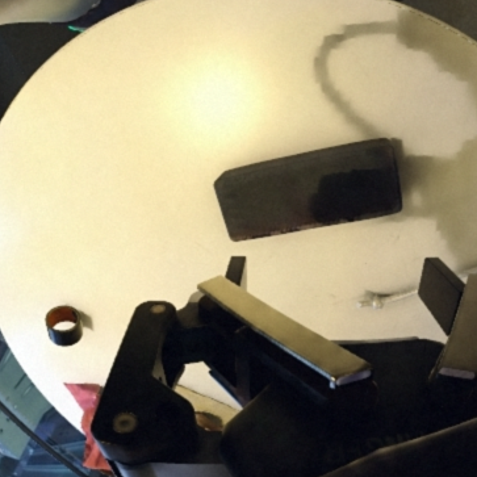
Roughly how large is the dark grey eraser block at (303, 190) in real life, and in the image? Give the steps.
Physical span ≈ 12.4 cm
Edges: (219, 205), (399, 174)
Span in pixels = √((399 - 219)² + (205 - 174)²) = 183 px
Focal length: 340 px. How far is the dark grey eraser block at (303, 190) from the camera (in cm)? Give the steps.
Depth = focal length · physical span / span in pixels = 340 · 12.4 / 183 = 23.0 cm
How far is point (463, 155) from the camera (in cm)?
22.0
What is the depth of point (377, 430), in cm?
6.1
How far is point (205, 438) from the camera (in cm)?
6.7
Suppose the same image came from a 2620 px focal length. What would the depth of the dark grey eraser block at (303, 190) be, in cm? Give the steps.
Depth = focal length · physical span / span in pixels = 2620 · 12.4 / 183 = 177.5 cm
